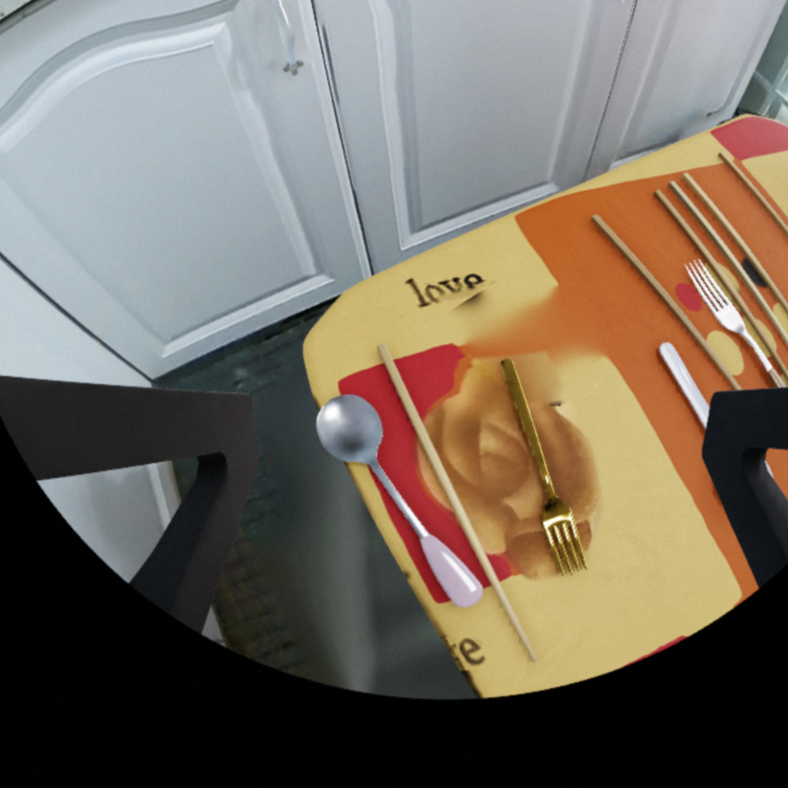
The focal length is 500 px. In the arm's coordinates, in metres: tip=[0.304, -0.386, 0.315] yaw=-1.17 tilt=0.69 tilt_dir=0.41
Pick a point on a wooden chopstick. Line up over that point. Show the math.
Wooden chopstick: pixel (707, 230)
Going straight down, the gripper lands at: (462, 524)
Gap right in the image ≈ 0.218 m
Gap up in the image ≈ 0.230 m
Image right, in the arm's axes = (cos(yaw), sin(yaw)) = (cos(-1.17), sin(-1.17)) = (0.390, -0.921)
Image up, in the arm's axes = (-sin(yaw), cos(yaw)) = (0.921, 0.390)
Move = gap right · image right + gap up · image up = 0.218 · (0.390, -0.921) + 0.230 · (0.921, 0.390) = (0.297, -0.111) m
New position = tip + move = (0.304, -0.386) + (0.297, -0.111) = (0.601, -0.497) m
Distance to move = √(0.297² + (-0.111)²) = 0.317 m
Lined up before moving (within 0.02 m)? 0.317 ≥ 0.02, so no
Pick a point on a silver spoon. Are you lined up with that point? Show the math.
Silver spoon: pixel (352, 431)
Going straight down, the gripper lands at: (462, 524)
Gap right in the image ≈ -0.071 m
Gap up in the image ≈ 0.061 m
Image right, in the arm's axes = (cos(yaw), sin(yaw)) = (cos(-1.17), sin(-1.17)) = (0.390, -0.921)
Image up, in the arm's axes = (-sin(yaw), cos(yaw)) = (0.921, 0.390)
Move = gap right · image right + gap up · image up = -0.071 · (0.390, -0.921) + 0.061 · (0.921, 0.390) = (0.028, 0.089) m
New position = tip + move = (0.304, -0.386) + (0.028, 0.089) = (0.332, -0.297) m
Distance to move = √(0.028² + 0.089²) = 0.093 m
Lined up (within 0.02 m)? 0.093 ≥ 0.02, so no
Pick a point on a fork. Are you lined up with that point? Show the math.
Fork: pixel (723, 317)
Going straight down, the gripper lands at: (462, 524)
Gap right in the image ≈ 0.210 m
Gap up in the image ≈ 0.145 m
Image right, in the arm's axes = (cos(yaw), sin(yaw)) = (cos(-1.17), sin(-1.17)) = (0.390, -0.921)
Image up, in the arm's axes = (-sin(yaw), cos(yaw)) = (0.921, 0.390)
Move = gap right · image right + gap up · image up = 0.210 · (0.390, -0.921) + 0.145 · (0.921, 0.390) = (0.215, -0.137) m
New position = tip + move = (0.304, -0.386) + (0.215, -0.137) = (0.519, -0.523) m
Distance to move = √(0.215² + (-0.137)²) = 0.255 m
Lined up (within 0.02 m)? 0.255 ≥ 0.02, so no
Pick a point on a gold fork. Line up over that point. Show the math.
Gold fork: pixel (557, 517)
Going straight down, the gripper lands at: (462, 524)
Gap right in the image ≈ 0.060 m
Gap up in the image ≈ 0.004 m
Image right, in the arm's axes = (cos(yaw), sin(yaw)) = (cos(-1.17), sin(-1.17)) = (0.390, -0.921)
Image up, in the arm's axes = (-sin(yaw), cos(yaw)) = (0.921, 0.390)
Move = gap right · image right + gap up · image up = 0.060 · (0.390, -0.921) + 0.004 · (0.921, 0.390) = (0.027, -0.054) m
New position = tip + move = (0.304, -0.386) + (0.027, -0.054) = (0.331, -0.440) m
Distance to move = √(0.027² + (-0.054)²) = 0.060 m
Lined up before moving (within 0.02 m)? 0.060 ≥ 0.02, so no
